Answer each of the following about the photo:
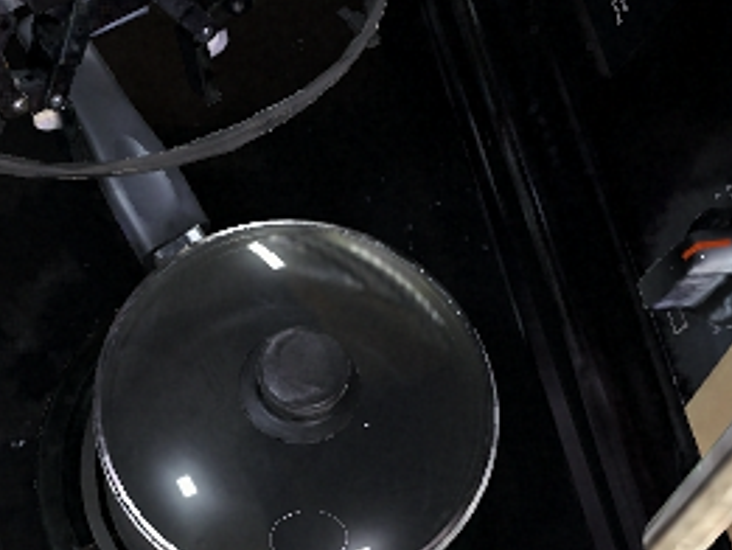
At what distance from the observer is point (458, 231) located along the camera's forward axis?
3.552 ft

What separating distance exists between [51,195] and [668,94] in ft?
1.19

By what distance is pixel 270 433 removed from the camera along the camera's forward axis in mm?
893

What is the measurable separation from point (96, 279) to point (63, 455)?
0.10 m

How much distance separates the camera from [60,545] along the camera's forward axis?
978 mm

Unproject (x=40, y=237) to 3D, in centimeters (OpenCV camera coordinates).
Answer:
(-17.7, -2.1, 105.4)

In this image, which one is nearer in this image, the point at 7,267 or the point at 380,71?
the point at 7,267

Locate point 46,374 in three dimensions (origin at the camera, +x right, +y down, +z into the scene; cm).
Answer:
(-16.9, 5.3, 102.2)

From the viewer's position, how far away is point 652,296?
83.9cm

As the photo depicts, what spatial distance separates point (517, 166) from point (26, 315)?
11.17 inches

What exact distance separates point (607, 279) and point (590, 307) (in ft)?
0.12

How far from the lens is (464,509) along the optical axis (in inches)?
35.77

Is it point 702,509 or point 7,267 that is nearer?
point 702,509

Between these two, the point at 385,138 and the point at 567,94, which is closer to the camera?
the point at 567,94

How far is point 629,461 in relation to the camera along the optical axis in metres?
1.02

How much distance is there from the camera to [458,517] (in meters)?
0.91

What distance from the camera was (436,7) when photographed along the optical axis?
113.2cm
